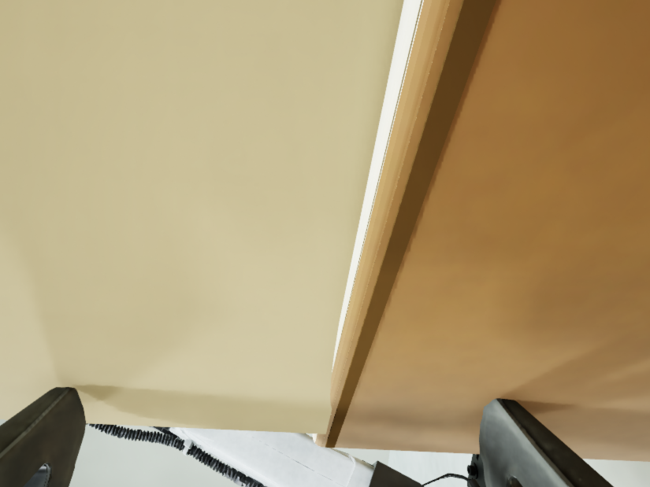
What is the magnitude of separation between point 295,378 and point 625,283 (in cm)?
6.1

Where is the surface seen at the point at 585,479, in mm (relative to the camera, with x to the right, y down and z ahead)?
(43, 39, 74)

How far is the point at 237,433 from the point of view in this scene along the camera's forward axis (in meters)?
0.390

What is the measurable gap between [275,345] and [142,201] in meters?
0.040

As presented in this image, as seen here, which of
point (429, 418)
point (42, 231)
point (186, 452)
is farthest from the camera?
point (186, 452)

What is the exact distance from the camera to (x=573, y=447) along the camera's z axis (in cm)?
12.2

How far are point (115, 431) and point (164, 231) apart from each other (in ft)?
1.348

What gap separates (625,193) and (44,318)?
92 mm

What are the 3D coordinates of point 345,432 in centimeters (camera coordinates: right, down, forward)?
(0.5, 5.0, 11.3)

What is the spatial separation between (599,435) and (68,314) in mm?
129

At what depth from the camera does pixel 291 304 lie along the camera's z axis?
7.2 centimetres

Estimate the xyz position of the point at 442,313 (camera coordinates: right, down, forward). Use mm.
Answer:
(19, 11, 70)

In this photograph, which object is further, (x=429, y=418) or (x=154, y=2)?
(x=429, y=418)

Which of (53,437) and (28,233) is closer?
(28,233)

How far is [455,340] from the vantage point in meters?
0.077

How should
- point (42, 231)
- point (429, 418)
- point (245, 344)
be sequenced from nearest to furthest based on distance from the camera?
point (42, 231) < point (245, 344) < point (429, 418)

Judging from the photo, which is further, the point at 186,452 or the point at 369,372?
the point at 186,452

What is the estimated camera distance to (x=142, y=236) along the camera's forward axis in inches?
2.35

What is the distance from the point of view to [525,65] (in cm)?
3.9

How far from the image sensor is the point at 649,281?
0.064 meters

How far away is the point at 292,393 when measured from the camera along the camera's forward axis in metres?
0.095

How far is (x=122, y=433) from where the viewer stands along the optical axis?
1.268 feet

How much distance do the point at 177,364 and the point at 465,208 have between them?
66 mm
